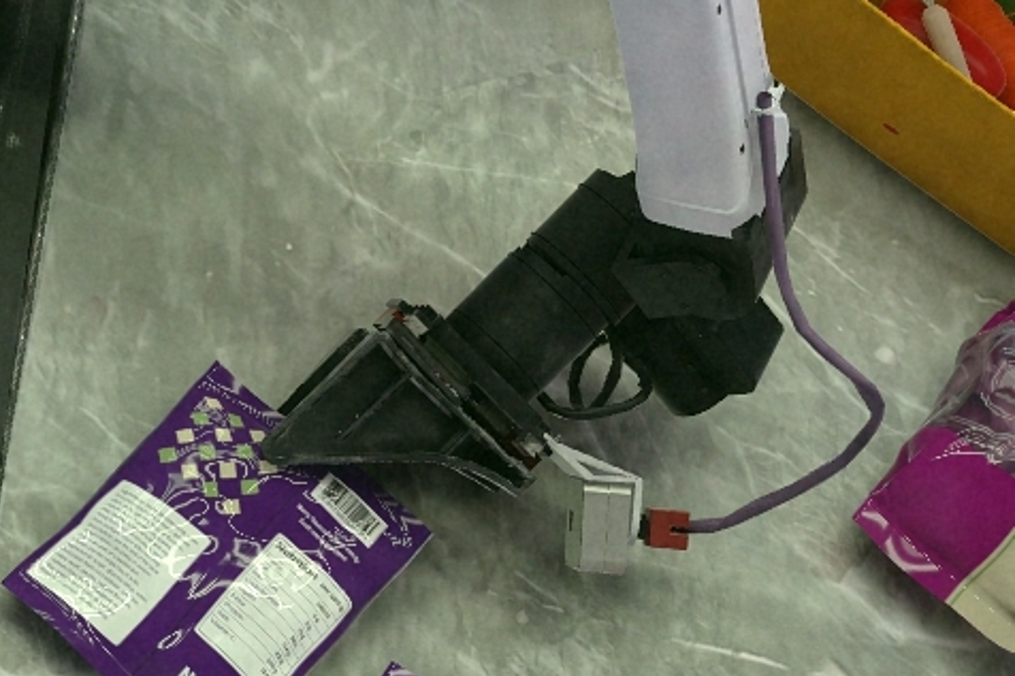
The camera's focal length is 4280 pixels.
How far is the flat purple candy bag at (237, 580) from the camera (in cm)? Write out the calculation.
Physical size ≈ 12.7 cm
Opposite edges: (114, 471), (323, 656)
Size in pixels = √((323 − 114)² + (656 − 471)²) = 279 px
Depth = focal length × physical size / size in pixels = 4280 × 12.7 / 279 = 194.8 cm
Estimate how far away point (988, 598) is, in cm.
207.2
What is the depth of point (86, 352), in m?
1.992
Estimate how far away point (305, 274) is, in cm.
204.8
